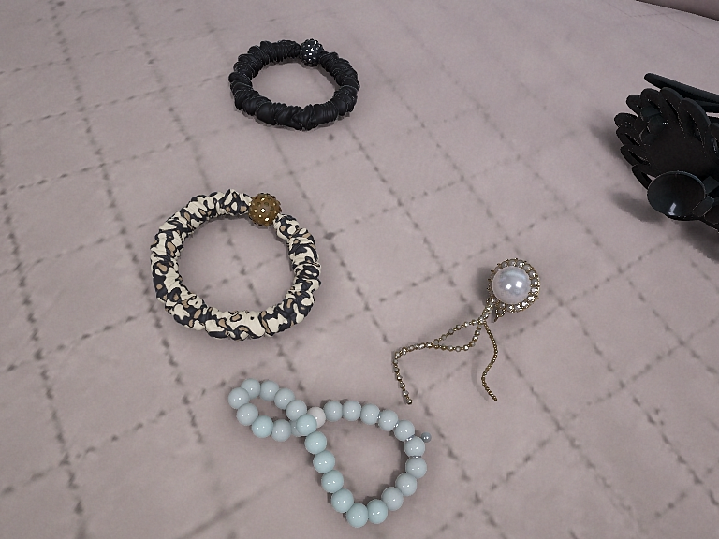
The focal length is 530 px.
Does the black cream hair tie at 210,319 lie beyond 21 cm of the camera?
no

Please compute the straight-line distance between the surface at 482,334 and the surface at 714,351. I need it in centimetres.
My estimate is 8.8 cm.

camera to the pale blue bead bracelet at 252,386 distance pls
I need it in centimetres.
About 15.5 cm from the camera.

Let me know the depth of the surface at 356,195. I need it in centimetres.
21.6 cm, roughly.

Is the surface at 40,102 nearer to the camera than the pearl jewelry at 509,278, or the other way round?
It looks like the pearl jewelry at 509,278 is nearer.

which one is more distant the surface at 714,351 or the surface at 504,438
The surface at 714,351.

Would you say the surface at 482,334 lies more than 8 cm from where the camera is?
yes

